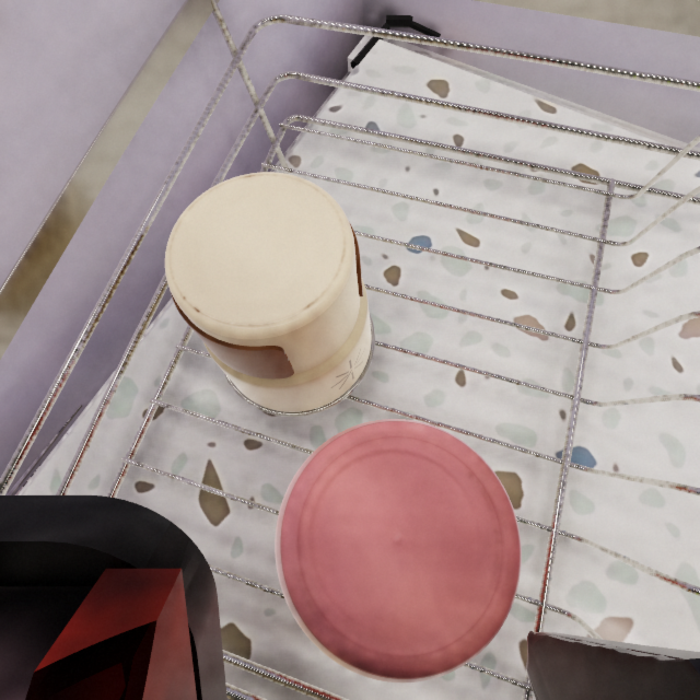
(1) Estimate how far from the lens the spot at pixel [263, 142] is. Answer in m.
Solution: 0.340 metres
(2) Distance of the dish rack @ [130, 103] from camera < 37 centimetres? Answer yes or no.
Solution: yes
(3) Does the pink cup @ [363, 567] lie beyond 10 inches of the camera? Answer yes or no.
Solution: no
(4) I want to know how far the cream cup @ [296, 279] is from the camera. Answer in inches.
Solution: 6.0 inches
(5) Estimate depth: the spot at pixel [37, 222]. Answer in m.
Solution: 0.219 metres
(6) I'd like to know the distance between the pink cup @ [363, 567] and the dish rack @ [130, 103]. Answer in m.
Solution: 0.188 metres
